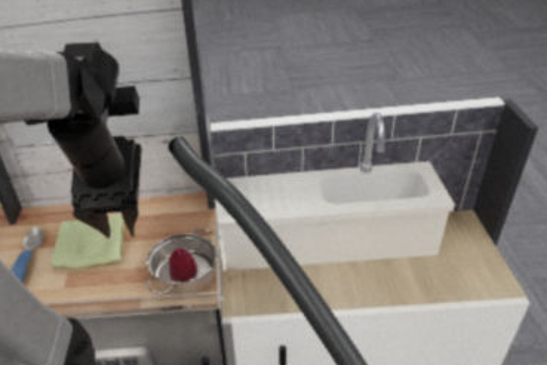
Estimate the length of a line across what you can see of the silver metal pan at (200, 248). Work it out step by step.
Physical size ≈ 9.9 cm
Edges: (146, 261), (214, 261)
Apparent size = 214 − 146 = 68 px
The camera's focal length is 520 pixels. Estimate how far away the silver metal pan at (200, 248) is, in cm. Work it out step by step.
Depth = focal length × physical size ÷ apparent size = 520 × 9.9 ÷ 68 = 75.7 cm
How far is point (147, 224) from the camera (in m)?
0.835
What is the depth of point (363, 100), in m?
2.294
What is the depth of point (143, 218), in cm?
84.8
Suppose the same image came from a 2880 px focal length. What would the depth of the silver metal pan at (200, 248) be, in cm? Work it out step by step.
Depth = focal length × physical size ÷ apparent size = 2880 × 9.9 ÷ 68 = 419.3 cm
